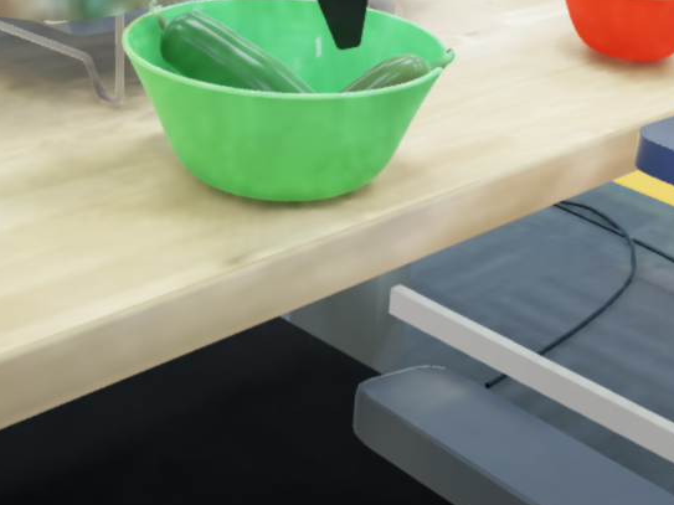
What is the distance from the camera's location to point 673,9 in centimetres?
87.3

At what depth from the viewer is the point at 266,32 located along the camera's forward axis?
74.9 centimetres

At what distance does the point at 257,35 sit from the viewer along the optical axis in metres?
0.748

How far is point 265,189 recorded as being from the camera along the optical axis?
2.159 feet

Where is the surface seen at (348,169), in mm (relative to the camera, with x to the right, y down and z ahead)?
(5, -40, 657)

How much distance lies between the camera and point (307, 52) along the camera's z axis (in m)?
0.750

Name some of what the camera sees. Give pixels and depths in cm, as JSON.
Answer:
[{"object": "red bowl", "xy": [639, 27], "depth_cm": 88.2}]

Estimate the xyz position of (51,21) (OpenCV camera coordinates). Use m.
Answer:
(-0.151, -0.123, 0.742)

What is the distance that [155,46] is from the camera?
2.320 ft

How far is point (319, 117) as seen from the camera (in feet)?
2.043

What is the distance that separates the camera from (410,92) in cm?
63.9
